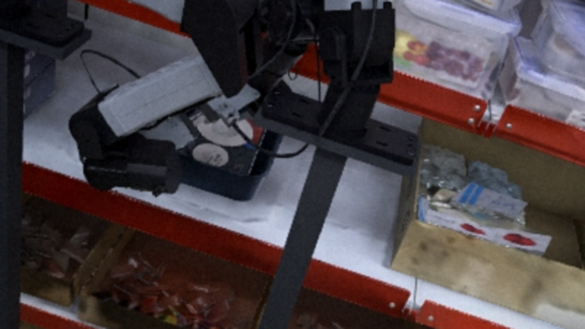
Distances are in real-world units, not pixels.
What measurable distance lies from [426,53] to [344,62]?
302 millimetres

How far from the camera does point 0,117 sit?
37.71 inches

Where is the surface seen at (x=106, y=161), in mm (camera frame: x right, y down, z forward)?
(-257, -4, 948)

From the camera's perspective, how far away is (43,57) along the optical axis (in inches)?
50.64

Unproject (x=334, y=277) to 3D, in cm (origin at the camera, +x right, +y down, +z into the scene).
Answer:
(7.0, 18.8, 113.3)

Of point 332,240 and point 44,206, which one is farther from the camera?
point 44,206

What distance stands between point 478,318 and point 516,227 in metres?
0.222

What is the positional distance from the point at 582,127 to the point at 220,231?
23.52 inches

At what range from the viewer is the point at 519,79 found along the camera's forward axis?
3.452 feet

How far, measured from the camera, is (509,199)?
128.1 cm

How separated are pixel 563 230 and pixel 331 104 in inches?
32.38

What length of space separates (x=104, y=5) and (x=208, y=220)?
1.269ft

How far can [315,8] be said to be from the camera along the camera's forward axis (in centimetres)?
86.4

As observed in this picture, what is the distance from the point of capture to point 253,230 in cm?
119.1

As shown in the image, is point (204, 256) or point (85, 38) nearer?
point (85, 38)

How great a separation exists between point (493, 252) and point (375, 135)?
15.62 inches

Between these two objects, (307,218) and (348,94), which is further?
(307,218)

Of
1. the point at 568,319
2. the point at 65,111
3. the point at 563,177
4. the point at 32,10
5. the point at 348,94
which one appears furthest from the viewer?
the point at 563,177

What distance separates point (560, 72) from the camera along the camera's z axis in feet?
3.482

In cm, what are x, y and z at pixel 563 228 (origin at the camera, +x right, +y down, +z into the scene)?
(57.4, 13.6, 143.5)

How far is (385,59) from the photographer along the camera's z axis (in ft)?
2.723

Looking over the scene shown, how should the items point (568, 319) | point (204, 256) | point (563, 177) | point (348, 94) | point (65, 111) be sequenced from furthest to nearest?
point (204, 256) > point (563, 177) > point (65, 111) > point (568, 319) > point (348, 94)

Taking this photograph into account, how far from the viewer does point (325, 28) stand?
798 millimetres
